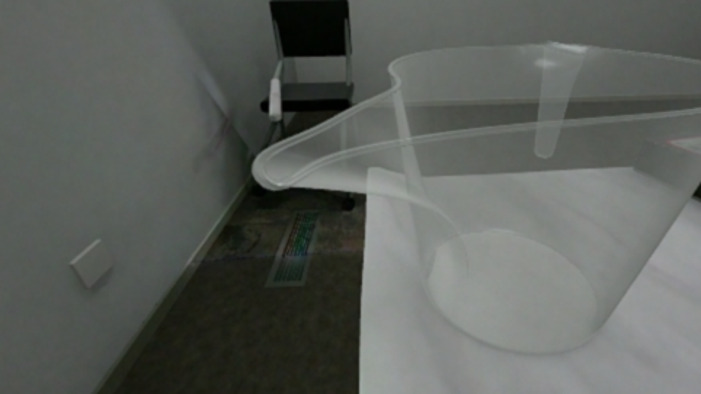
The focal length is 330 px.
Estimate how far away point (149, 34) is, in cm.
106.7
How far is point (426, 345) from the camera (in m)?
0.184
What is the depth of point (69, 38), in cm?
78.8
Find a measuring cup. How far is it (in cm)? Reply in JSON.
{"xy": [572, 137], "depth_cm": 8.9}
